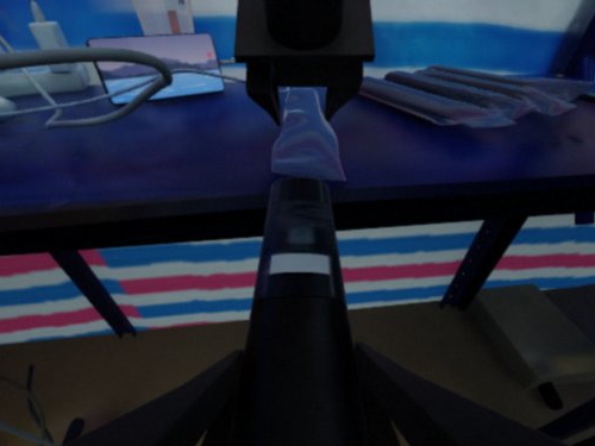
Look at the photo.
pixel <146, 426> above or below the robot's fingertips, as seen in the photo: Below.
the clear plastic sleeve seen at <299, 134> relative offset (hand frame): 0 centimeters left, then 9 centimeters up, then 17 centimeters forward.
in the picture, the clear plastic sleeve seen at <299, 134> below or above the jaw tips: Above.
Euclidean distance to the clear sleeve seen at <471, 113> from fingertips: 32 centimeters.
